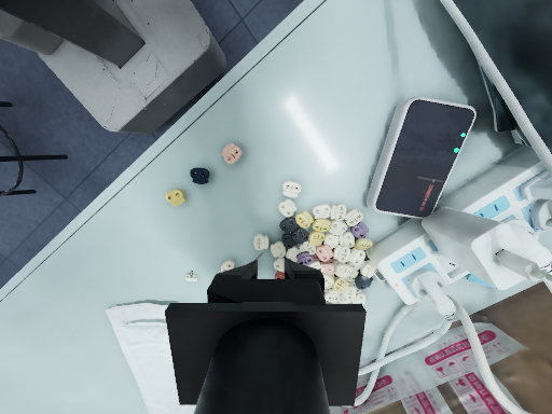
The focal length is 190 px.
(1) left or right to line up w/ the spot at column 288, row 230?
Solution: Right.
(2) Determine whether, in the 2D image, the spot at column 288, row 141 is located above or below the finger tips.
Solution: Above.
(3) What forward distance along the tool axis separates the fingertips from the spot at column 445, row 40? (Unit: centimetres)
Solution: About 0.5 cm.
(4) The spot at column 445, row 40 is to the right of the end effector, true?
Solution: Yep.
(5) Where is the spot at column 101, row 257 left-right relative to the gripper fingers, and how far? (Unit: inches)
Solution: Left by 8.2 in.
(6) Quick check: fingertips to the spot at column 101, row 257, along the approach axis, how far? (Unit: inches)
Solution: About 1.2 in.
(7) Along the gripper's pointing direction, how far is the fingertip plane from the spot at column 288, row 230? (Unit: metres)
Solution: About 0.018 m.
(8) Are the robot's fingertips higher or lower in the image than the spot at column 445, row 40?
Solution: Lower.
